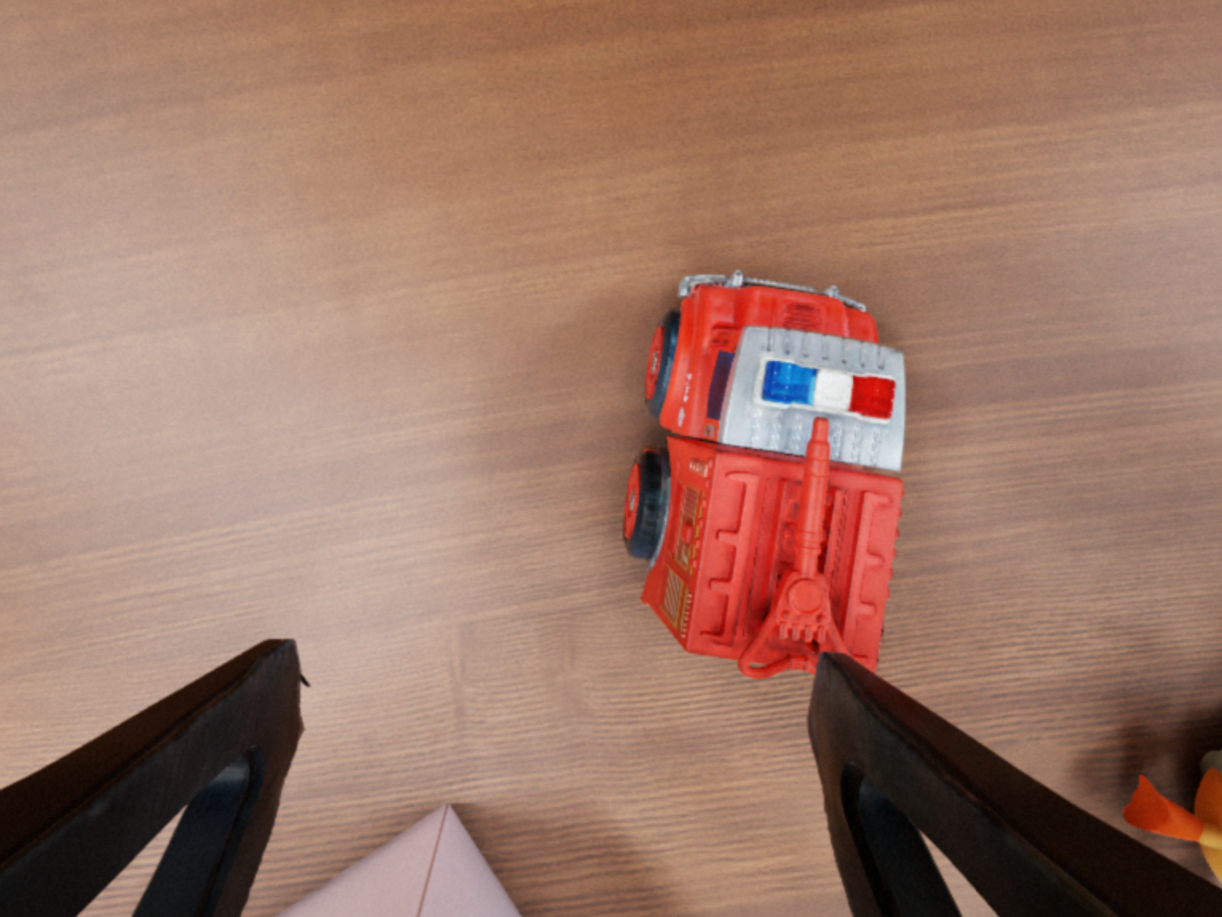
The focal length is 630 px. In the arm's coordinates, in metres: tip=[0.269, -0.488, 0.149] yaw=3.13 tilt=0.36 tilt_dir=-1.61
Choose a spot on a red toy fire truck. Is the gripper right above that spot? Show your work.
Red toy fire truck: pixel (767, 389)
Going straight down, the gripper lands at: (553, 522)
Error right in the picture: about 0.045 m
Error up in the picture: about 0.044 m
Picture right, in the arm's axes = (cos(yaw), sin(yaw)) = (cos(3.13), sin(3.13)) = (-1.000, 0.012)
Picture up, in the arm's axes = (-sin(yaw), cos(yaw)) = (-0.012, -1.000)
Move = error right * picture right + error up * picture up = 0.045 * (-1.000, 0.012) + 0.044 * (-0.012, -1.000) = (-0.046, -0.043) m
New position = tip + move = (0.269, -0.488) + (-0.046, -0.043) = (0.223, -0.531) m
Distance to move = sqrt((-0.046)^2 + (-0.043)^2) = 0.063 m
Lined up (within 0.02 m)? 0.063 >= 0.02, so no
